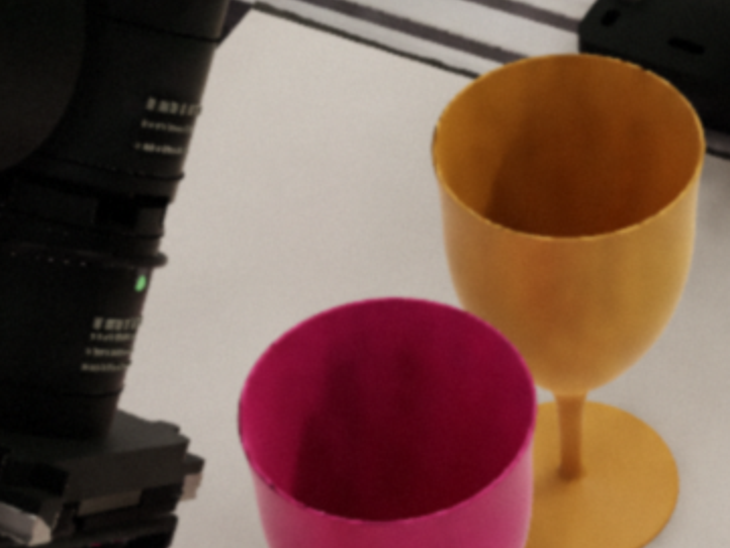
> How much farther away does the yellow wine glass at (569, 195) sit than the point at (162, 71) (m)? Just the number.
0.281
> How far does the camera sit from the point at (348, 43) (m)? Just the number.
1.041
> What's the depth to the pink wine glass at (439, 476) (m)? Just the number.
0.750
